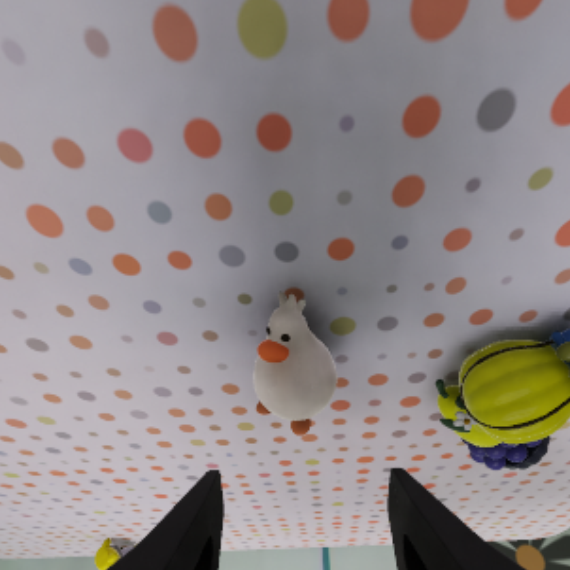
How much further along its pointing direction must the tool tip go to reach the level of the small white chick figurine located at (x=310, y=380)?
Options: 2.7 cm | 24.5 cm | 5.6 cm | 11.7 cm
2.7 cm
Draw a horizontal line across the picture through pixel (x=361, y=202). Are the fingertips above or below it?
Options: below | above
below
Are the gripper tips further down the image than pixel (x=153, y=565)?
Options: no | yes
no
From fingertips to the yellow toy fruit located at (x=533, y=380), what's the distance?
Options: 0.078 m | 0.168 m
0.078 m
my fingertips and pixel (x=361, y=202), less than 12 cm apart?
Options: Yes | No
Yes
